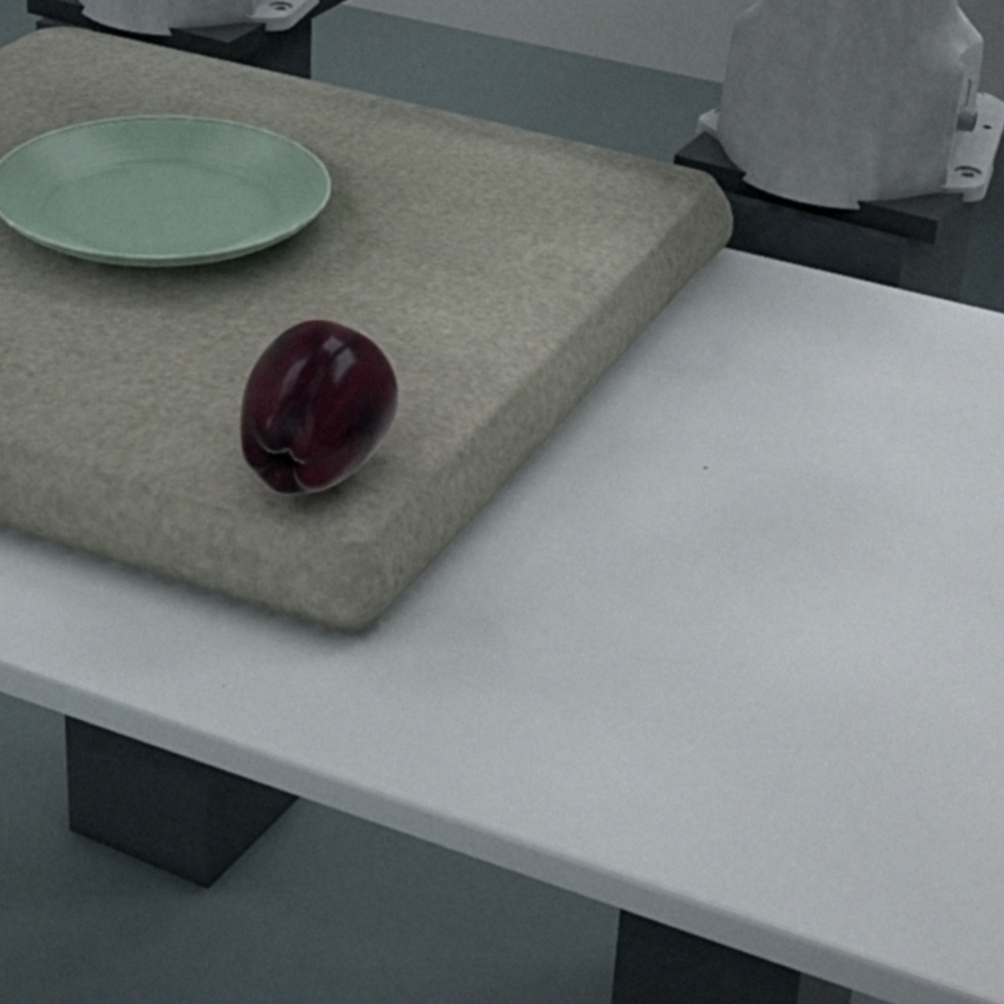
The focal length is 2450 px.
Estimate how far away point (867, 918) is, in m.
0.92
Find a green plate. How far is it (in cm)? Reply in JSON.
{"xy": [102, 199], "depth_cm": 131.6}
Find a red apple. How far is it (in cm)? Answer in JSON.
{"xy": [339, 388], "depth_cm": 104.5}
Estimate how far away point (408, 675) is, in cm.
104.3
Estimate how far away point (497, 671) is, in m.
1.05
